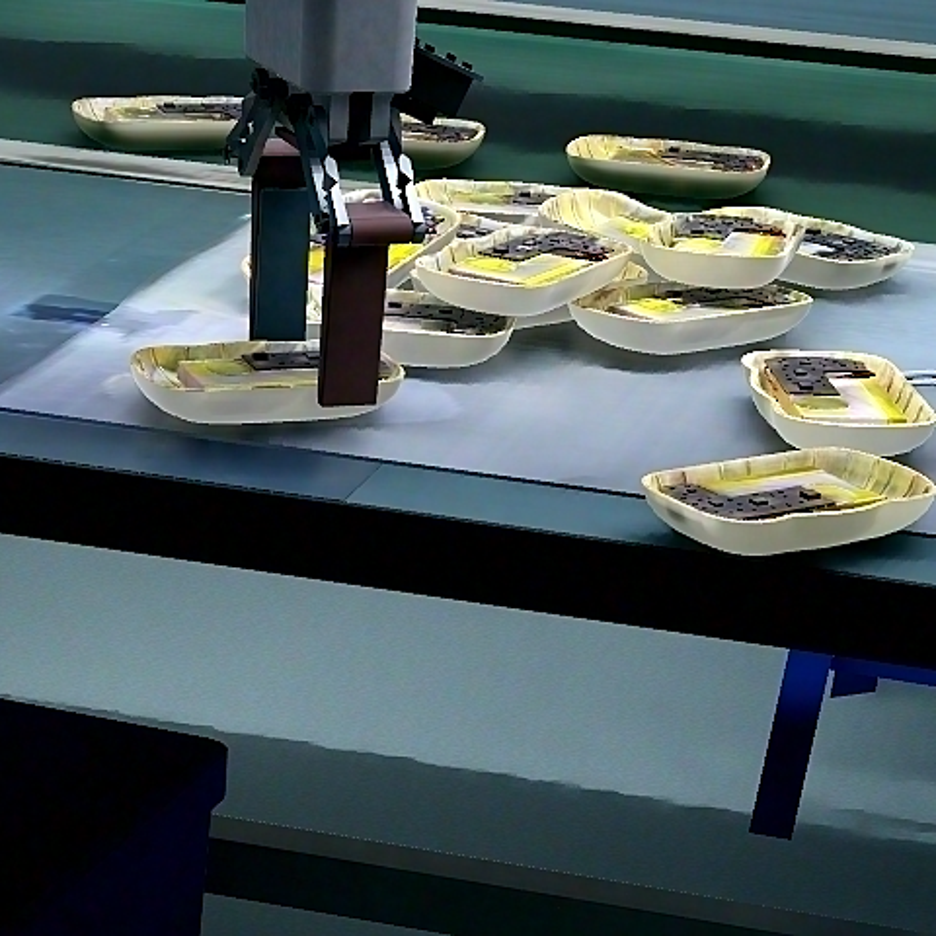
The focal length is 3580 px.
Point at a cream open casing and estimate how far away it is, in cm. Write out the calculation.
Position in the image: (652, 172)
Edges: (567, 158), (764, 176)
Apparent size = sqrt((764 - 567)^2 + (176 - 158)^2) = 198 px
Real size ≈ 9.4 cm
Distance = focal length * real size / apparent size = 3580 * 9.4 / 198 = 170.0 cm
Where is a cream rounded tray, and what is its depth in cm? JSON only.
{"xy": [474, 281], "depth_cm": 135.6}
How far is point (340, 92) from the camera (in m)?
1.234
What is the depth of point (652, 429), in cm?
130.5
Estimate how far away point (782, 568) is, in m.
1.168
